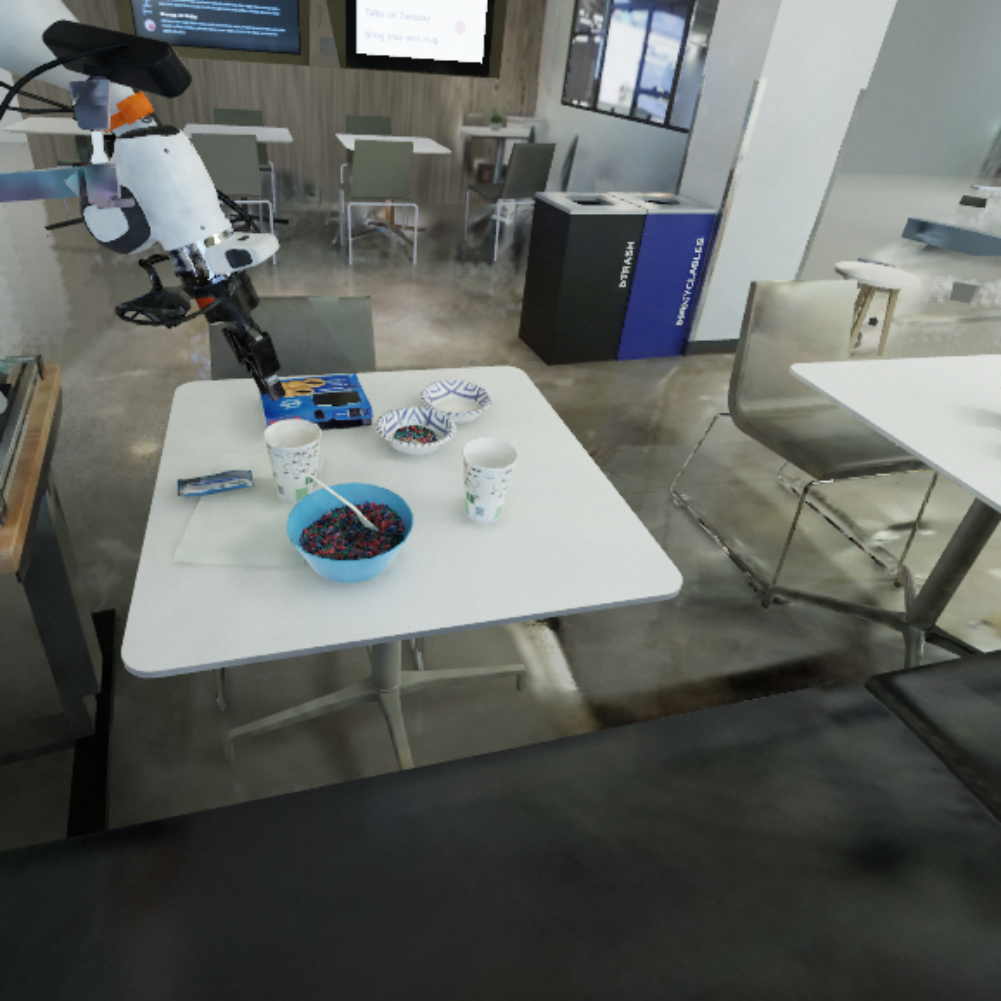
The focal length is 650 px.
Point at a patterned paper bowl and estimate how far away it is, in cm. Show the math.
Pixel: (426, 415)
Edge pixels: (376, 430), (455, 430)
Size in the image = 455 - 376 = 79 px
True size ~ 14.5 cm
Depth = focal length * true size / size in the image = 650 * 14.5 / 79 = 119.3 cm
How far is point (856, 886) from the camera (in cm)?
85.1
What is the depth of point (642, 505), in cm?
242.1
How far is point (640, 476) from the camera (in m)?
2.593
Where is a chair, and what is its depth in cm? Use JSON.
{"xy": [770, 322], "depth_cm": 210.4}
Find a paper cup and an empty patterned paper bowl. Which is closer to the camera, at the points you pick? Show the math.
Paper cup: at (479, 460), depth ~ 105.4 cm
Empty patterned paper bowl: at (465, 405), depth ~ 136.6 cm
Depths: 105.4 < 136.6
Answer: paper cup
